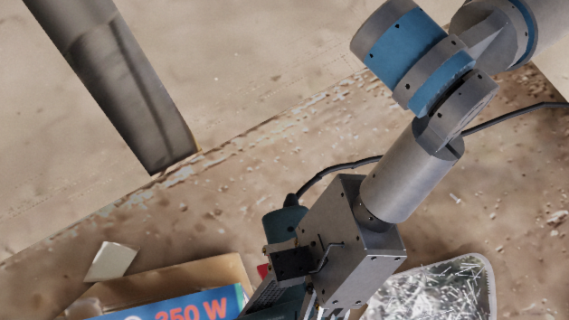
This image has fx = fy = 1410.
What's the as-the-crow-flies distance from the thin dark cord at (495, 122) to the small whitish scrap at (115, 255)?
About 42 cm

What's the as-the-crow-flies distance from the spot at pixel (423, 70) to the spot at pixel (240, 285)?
About 44 cm

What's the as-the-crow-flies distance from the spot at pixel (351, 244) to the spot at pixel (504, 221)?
About 38 cm

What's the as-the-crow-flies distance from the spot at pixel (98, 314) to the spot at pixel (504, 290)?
About 42 cm

